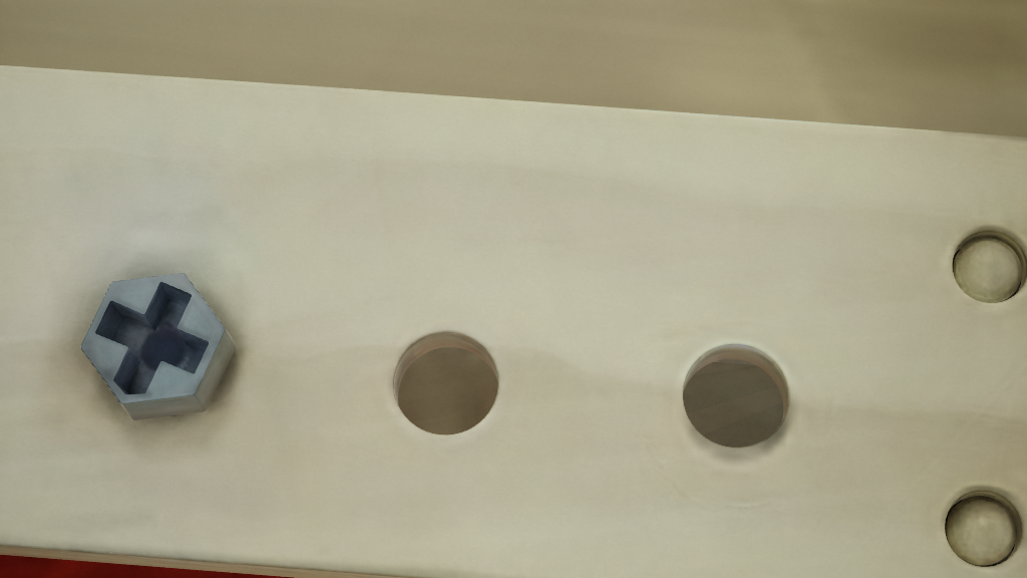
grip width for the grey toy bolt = 1.7 cm.
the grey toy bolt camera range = 34.4 cm.
